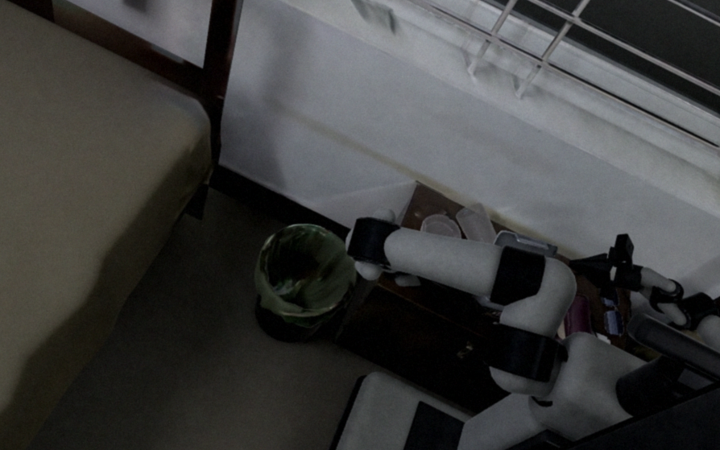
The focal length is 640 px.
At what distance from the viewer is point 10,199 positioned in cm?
115.5

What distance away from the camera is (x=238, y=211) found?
74.87 inches

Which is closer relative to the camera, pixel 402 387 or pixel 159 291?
pixel 402 387

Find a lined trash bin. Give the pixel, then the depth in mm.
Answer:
(309, 284), 1743 mm

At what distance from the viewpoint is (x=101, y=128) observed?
1.292 metres

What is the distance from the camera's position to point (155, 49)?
136.9 cm

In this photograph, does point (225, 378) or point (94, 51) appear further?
point (225, 378)

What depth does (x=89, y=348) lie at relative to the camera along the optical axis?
4.064ft

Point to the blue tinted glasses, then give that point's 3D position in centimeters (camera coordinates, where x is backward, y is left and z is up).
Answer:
(613, 323), at (-151.4, -59.9, -23.2)

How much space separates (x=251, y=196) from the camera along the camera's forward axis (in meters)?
1.876

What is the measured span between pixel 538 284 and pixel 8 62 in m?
1.146

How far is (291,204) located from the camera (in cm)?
183.8

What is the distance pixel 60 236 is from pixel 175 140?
1.030 feet

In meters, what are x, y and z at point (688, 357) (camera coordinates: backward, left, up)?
(-0.772, -0.395, -0.159)

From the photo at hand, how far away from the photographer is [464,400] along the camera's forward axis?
1.722 metres

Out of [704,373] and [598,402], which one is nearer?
[704,373]

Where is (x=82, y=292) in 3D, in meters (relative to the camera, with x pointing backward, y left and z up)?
(-1.113, 0.488, -0.119)

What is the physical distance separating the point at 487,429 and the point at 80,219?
32.48 inches

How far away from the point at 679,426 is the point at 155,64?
1218 millimetres
